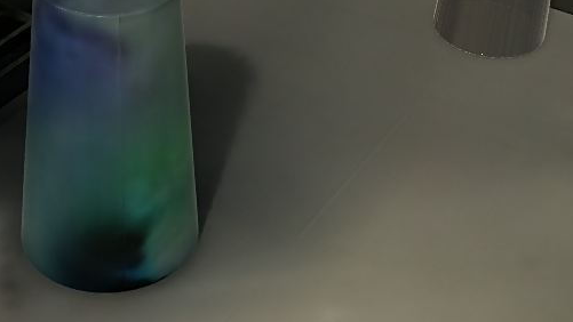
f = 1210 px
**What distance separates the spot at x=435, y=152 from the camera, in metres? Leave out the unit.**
0.634

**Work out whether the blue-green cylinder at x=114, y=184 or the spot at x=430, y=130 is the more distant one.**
spot at x=430, y=130

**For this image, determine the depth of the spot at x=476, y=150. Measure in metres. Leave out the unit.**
0.638

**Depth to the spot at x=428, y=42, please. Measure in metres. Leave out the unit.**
0.719

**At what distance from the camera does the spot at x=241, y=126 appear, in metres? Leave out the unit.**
0.641

